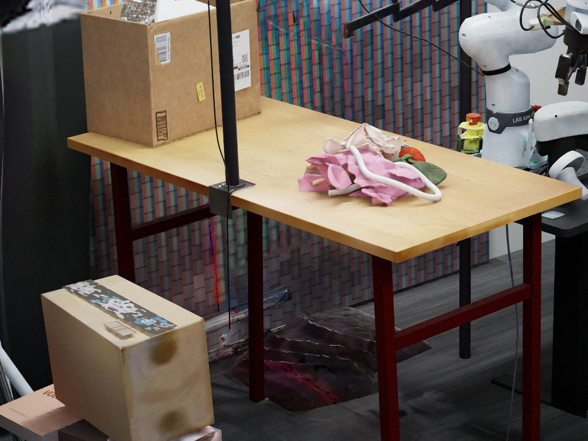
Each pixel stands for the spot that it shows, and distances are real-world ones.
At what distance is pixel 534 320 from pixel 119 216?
1.119 meters

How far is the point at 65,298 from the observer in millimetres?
3790

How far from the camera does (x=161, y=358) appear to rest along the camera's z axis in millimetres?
3631

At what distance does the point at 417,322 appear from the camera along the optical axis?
567.9 centimetres

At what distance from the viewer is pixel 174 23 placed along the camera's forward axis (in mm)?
4508

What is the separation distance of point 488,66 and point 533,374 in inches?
30.94

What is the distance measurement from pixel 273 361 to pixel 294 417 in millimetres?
284

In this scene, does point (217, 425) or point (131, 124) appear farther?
point (217, 425)

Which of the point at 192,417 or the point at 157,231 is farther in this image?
the point at 157,231

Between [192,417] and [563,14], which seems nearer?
[192,417]

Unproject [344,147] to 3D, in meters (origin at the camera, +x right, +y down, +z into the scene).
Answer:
(0.115, -0.167, 4.158)

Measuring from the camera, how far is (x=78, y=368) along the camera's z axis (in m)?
3.756

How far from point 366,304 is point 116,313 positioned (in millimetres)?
2216

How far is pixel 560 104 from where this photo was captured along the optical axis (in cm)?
445.9

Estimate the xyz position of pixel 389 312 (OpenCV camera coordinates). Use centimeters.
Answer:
(20.6, 19.9, 395.0)

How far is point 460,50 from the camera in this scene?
5.104 metres

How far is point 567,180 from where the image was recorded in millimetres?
4389
